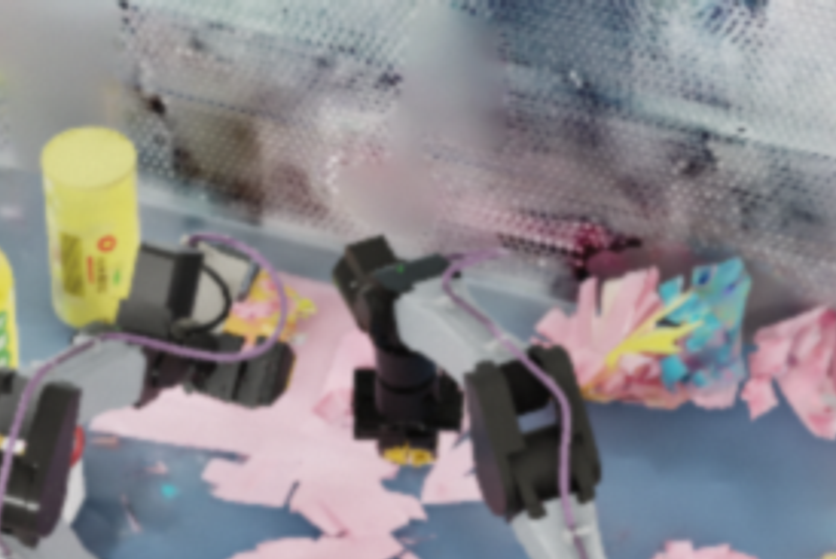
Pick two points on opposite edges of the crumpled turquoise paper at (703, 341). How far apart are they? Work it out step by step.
Physical size ≈ 13.1 cm
Endpoints: (702, 406), (706, 266)
Size in pixels = sqrt((706 - 702)^2 + (406 - 266)^2) = 140 px
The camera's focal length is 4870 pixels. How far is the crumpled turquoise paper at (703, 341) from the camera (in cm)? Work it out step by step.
Distance = focal length * physical size / size in pixels = 4870 * 13.1 / 140 = 455.7 cm
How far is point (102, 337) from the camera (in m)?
4.12
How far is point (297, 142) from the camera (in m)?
4.71
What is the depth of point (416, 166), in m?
4.67
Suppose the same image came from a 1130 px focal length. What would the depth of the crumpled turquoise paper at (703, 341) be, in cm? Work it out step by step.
Distance = focal length * physical size / size in pixels = 1130 * 13.1 / 140 = 105.7 cm
